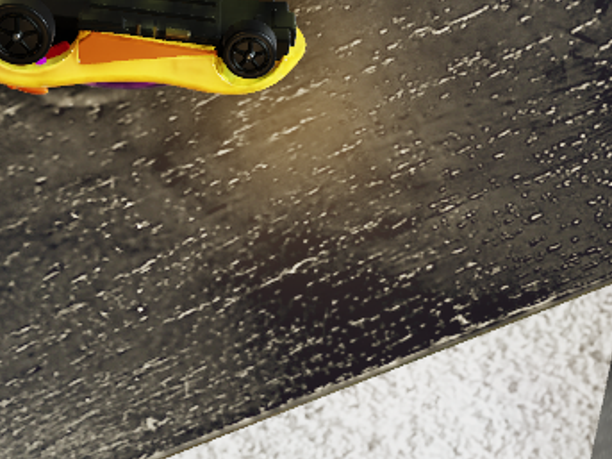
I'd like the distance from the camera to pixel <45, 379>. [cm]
29.6
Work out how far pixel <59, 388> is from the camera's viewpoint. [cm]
29.8
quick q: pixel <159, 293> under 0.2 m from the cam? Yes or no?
no
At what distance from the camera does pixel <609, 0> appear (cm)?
24.5
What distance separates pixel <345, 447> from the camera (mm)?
830
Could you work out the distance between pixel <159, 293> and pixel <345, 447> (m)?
0.571
